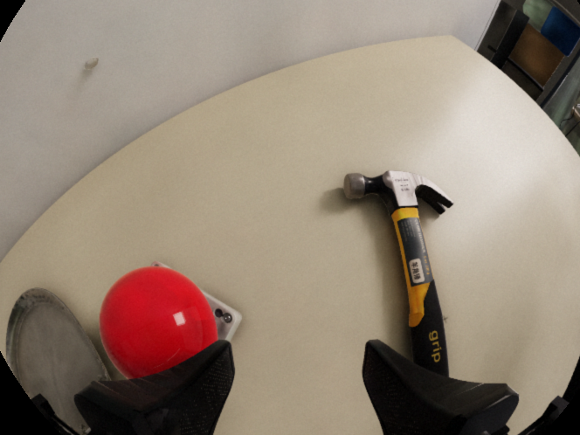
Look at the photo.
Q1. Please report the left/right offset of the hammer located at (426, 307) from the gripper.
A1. 4.0 inches right, roughly.

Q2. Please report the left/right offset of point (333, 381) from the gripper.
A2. 1.0 inches right, roughly.

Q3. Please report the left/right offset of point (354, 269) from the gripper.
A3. 1.8 inches right, roughly.

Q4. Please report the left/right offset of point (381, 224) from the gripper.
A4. 3.0 inches right, roughly.

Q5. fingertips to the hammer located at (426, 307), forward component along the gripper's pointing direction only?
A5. Roughly 2.5 inches ahead of the tips.

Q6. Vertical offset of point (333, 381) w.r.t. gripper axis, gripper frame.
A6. A correction of 2.7 inches down.

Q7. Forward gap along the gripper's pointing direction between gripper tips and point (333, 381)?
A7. Approximately 2.2 inches.

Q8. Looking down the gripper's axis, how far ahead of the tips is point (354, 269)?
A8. That'd be 3.9 inches.

